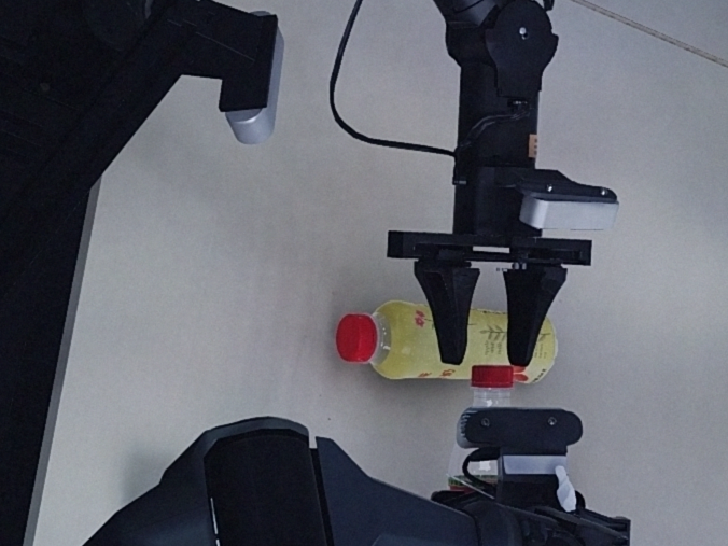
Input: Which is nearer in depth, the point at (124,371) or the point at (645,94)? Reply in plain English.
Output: It looks like the point at (124,371) is nearer.
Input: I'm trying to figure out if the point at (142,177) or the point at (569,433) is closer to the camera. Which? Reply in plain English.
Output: The point at (569,433).
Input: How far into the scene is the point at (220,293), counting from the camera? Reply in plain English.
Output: The point at (220,293) sits about 2.07 m away.
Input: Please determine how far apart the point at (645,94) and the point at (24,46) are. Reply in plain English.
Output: About 0.64 m apart.
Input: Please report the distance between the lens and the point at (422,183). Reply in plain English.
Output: Looks like 2.24 m.
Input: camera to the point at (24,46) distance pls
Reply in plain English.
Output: Close to 2.11 m.
